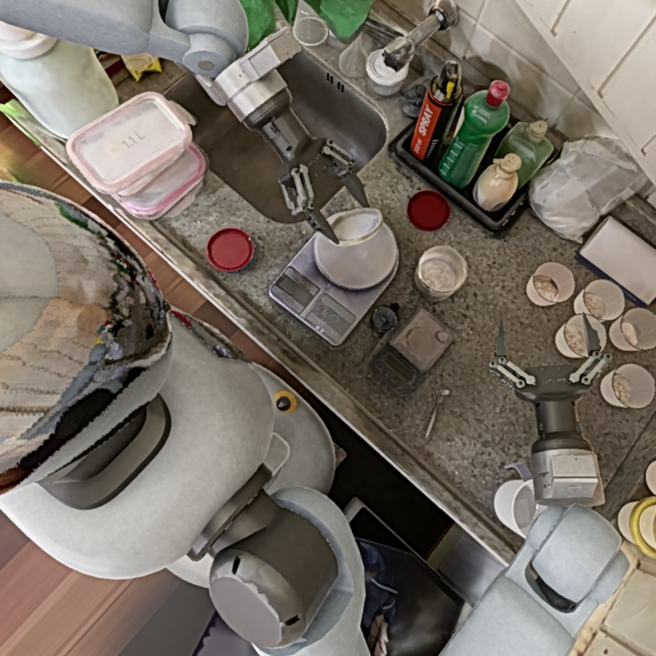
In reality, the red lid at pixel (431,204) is 3.2 in wide.
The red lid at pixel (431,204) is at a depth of 38.2 in.
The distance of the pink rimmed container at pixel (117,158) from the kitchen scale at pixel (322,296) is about 15.2 in.
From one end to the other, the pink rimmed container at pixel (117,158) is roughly 7.4 in.
